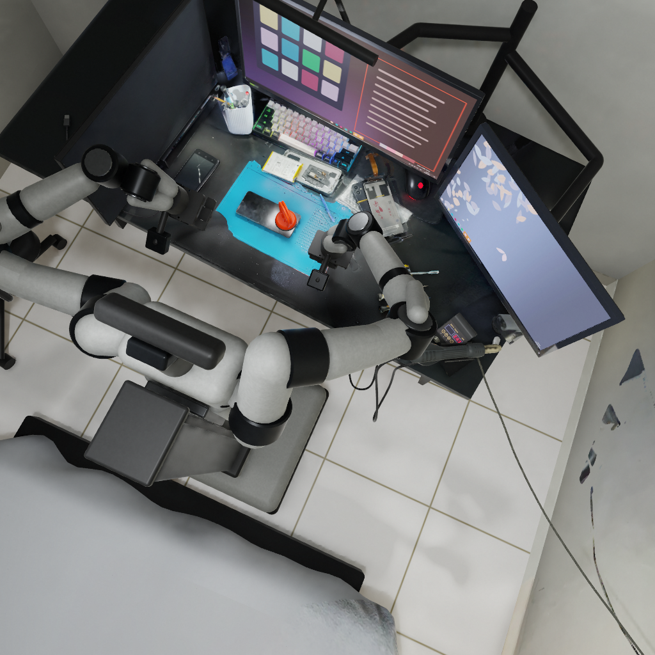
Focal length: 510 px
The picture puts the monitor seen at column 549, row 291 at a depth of 3.5 ft.
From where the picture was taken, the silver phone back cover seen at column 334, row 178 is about 4.6 ft away.
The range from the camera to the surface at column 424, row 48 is 4.8 ft.
